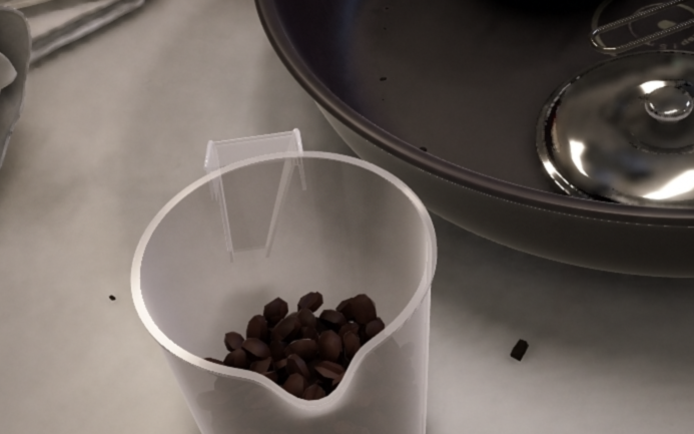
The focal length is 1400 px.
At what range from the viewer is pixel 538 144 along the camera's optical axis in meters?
0.50

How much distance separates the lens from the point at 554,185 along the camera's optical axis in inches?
19.22

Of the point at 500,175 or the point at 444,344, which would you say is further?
the point at 500,175

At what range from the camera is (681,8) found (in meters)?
0.55

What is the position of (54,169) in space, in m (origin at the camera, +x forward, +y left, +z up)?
(0.531, 0.111, 0.018)

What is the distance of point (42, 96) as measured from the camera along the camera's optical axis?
56.3 cm

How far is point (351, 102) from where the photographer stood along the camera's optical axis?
52.6 centimetres

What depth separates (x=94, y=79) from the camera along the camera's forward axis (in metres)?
0.57

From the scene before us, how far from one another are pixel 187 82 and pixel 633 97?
17.6 centimetres

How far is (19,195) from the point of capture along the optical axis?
52.3 centimetres

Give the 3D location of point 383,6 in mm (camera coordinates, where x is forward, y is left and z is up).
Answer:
(573, -15, 86)

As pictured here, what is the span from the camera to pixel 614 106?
0.50 m

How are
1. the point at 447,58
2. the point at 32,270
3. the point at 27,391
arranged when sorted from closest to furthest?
the point at 27,391, the point at 32,270, the point at 447,58

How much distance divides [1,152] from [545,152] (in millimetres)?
199

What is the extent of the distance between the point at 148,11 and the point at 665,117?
0.23 m

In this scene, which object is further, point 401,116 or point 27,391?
point 401,116

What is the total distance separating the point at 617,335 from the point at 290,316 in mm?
105

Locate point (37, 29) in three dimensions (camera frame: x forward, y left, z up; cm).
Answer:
(58.2, 12.9, 7.8)

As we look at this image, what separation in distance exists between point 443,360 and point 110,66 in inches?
8.22

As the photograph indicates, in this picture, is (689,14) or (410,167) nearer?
(410,167)

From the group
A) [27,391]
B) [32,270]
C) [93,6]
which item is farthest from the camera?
[93,6]

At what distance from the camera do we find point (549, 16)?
1.825ft

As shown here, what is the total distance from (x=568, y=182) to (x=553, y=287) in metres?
0.04
